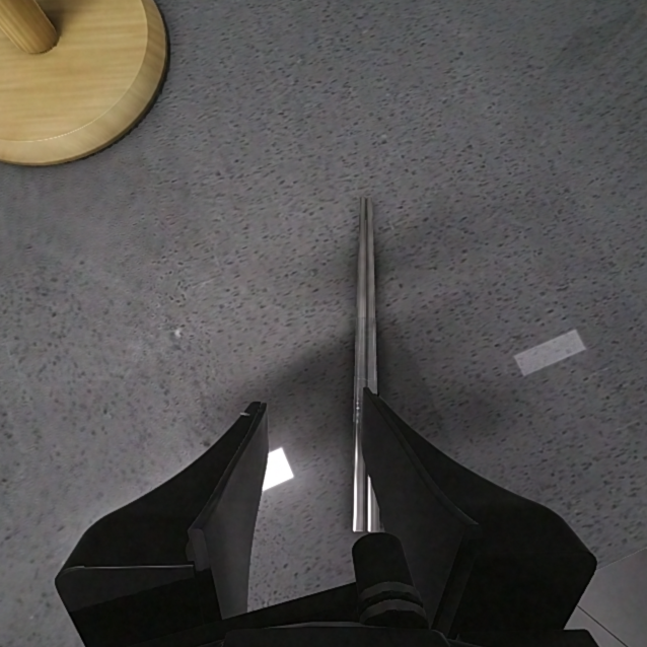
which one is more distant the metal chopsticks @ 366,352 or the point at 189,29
the point at 189,29
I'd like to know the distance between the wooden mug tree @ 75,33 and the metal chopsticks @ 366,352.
261 millimeters
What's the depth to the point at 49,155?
187 millimeters
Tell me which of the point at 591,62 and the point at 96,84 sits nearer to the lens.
the point at 96,84
